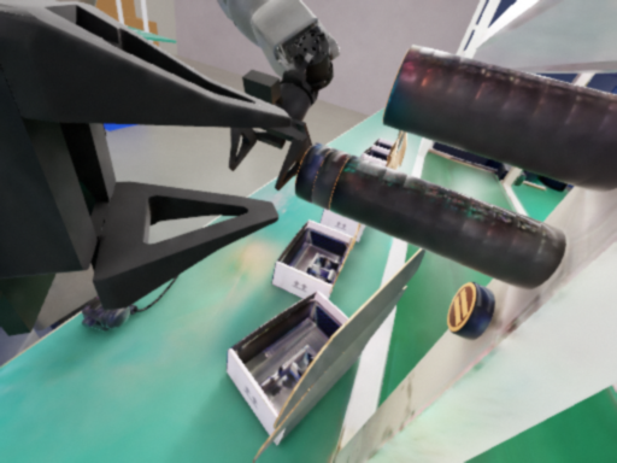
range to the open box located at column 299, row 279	48.5cm.
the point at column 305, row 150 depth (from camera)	39.5cm.
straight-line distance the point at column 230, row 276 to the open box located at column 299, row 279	13.7cm.
